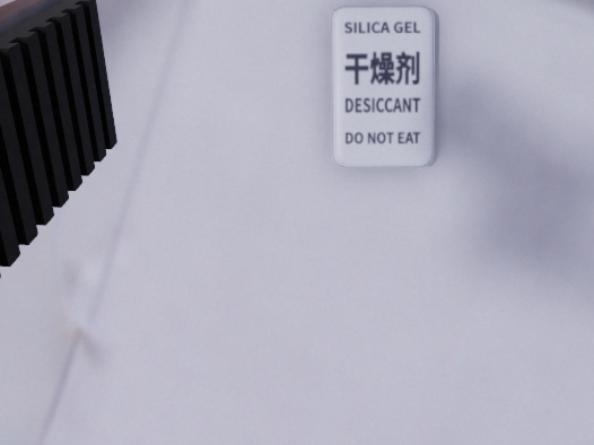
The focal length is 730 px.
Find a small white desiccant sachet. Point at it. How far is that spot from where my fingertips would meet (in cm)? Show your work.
Where the fingertips would meet: pixel (386, 51), depth ≈ 10.9 cm
Small white desiccant sachet: pixel (391, 41), depth ≈ 20.0 cm
Forward = object depth − fingertip depth = 20.0 − 10.9 = 9.1 cm
Right of the fingertips ≈ 0.4 cm
Down from the fingertips ≈ -2.0 cm
Straight-line distance = √(forward² + right² + down²) = √(9.1² + 0.4² + (-2.0)²) = 9.3 cm
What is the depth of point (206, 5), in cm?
20.4
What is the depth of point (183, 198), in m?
0.209
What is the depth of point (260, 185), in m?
0.208
